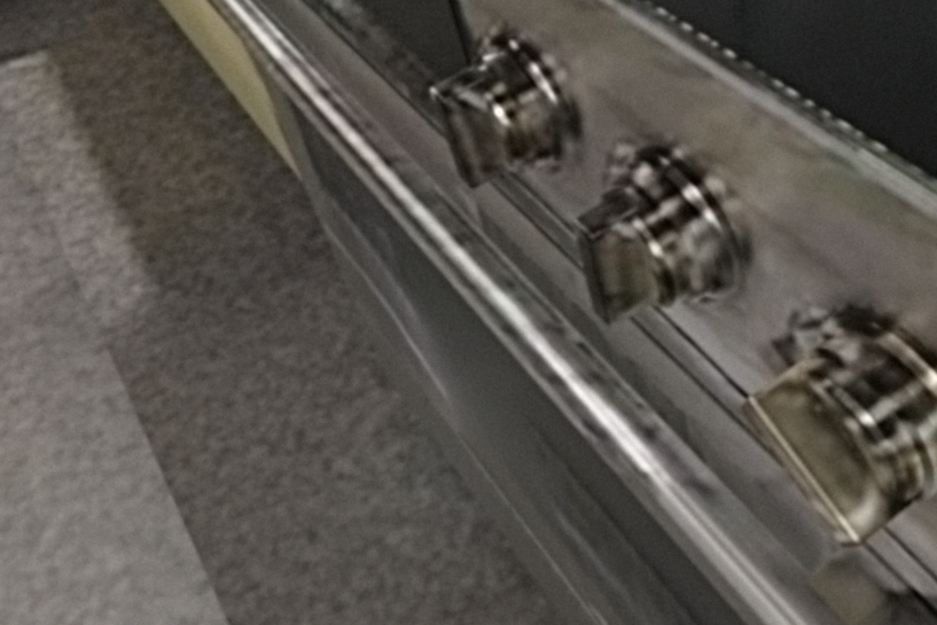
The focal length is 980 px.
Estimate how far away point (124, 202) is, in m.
1.65
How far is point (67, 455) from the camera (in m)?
1.29
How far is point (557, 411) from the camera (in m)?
0.57
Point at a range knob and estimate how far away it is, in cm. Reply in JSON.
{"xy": [864, 451], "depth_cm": 22.5}
